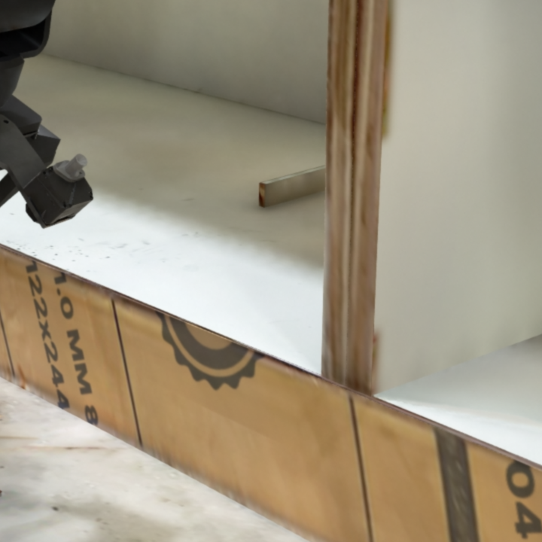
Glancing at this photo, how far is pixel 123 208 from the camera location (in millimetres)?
1269

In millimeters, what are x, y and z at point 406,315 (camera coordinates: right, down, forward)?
(80, 26, 912)

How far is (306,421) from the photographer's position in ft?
3.115

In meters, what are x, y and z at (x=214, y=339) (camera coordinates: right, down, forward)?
(-0.036, 0.045, 1.002)

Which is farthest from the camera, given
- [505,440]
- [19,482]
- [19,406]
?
[19,406]

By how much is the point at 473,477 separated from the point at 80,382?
366 millimetres

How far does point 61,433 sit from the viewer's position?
1106 millimetres

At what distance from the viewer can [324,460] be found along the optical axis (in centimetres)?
94.2

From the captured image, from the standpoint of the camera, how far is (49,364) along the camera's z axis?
114.8cm

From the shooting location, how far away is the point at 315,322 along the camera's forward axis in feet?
3.360

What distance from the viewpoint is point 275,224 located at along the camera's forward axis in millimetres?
1235

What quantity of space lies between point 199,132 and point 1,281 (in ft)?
1.337

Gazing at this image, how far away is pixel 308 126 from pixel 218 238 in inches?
15.46

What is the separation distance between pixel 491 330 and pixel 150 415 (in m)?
0.248

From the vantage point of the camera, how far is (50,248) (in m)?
1.163

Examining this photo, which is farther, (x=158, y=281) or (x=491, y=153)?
(x=158, y=281)
